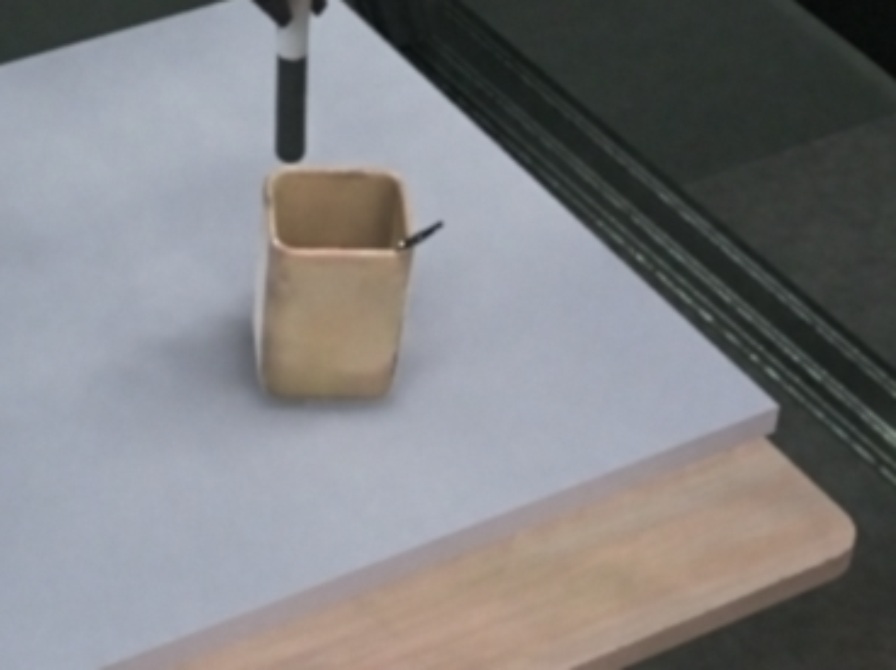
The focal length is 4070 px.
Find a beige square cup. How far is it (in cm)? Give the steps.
Position in the image: (331, 258)
Edges: (327, 400), (340, 167)
Size in the image = √((340 − 327)² + (400 − 167)²) = 233 px
True size ≈ 13.0 cm
Distance = focal length × true size / size in the image = 4070 × 13.0 / 233 = 227.1 cm
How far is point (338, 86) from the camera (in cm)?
253.3
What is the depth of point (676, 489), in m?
2.28
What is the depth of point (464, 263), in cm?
239.7
